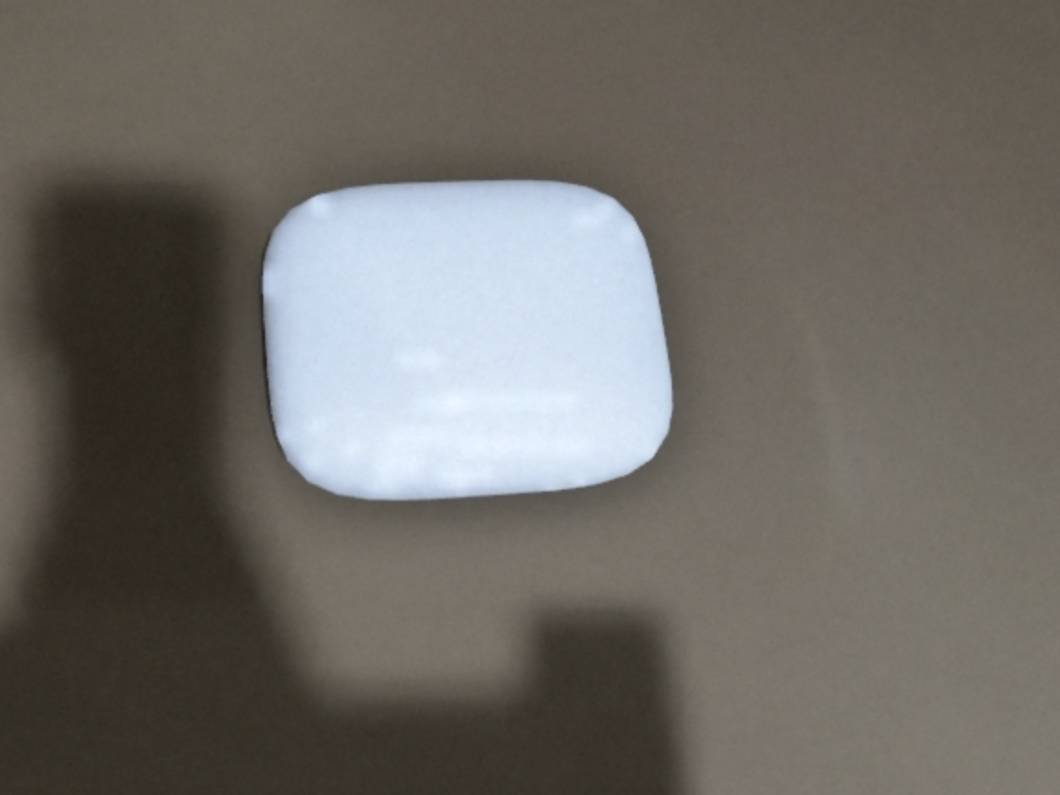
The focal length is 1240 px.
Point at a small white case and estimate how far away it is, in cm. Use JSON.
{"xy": [512, 276], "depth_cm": 17.6}
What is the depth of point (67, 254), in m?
0.19
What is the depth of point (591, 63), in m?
0.21
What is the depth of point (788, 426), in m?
0.19
